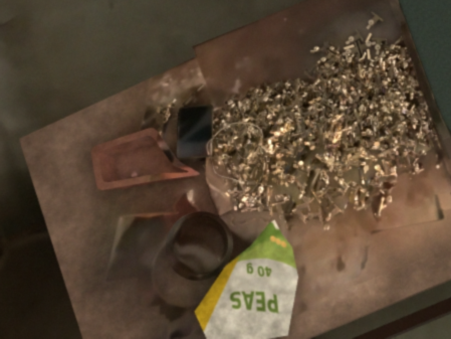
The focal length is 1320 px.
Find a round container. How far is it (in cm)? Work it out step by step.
Pixel: (191, 241)
Endpoints: (199, 211), (199, 280)
Size in the image = 280 − 211 = 69 px
Real size ≈ 16.8 cm
Depth = focal length × real size ÷ size in the image = 1320 × 16.8 ÷ 69 = 321.4 cm
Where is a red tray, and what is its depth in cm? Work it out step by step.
Pixel: (152, 163)
Endpoints: (140, 130), (148, 185)
Size in the image = √((148 − 140)² + (185 − 130)²) = 56 px
Real size ≈ 13.5 cm
Depth = focal length × real size ÷ size in the image = 1320 × 13.5 ÷ 56 = 318.2 cm
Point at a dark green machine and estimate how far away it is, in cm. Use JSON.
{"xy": [449, 53], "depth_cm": 253.5}
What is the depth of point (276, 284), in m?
3.101
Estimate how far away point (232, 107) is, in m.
3.272
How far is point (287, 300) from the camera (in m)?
3.092
